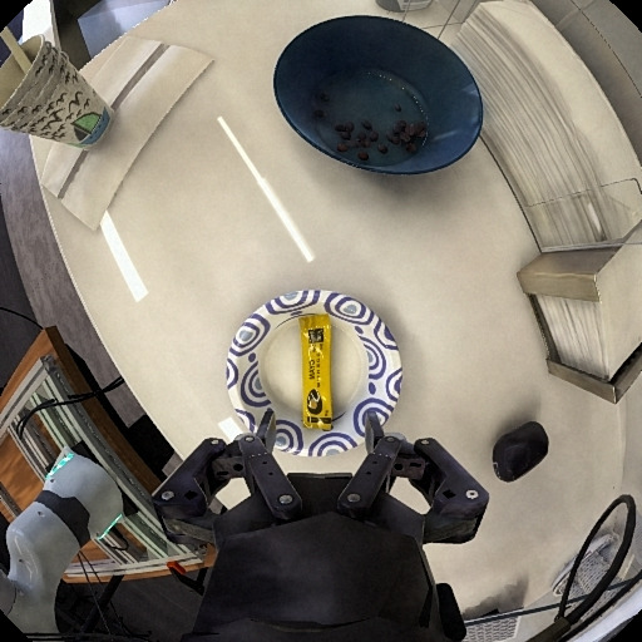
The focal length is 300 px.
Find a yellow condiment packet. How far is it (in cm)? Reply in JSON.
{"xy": [312, 396], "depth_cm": 26.1}
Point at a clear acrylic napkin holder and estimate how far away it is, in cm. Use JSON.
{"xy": [618, 207], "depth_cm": 13.6}
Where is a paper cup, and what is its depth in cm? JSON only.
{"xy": [69, 107], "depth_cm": 15.1}
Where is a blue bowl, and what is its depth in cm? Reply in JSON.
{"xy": [361, 79], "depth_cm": 23.3}
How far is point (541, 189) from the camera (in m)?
0.221
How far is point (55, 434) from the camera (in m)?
0.391
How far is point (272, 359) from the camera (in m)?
0.275
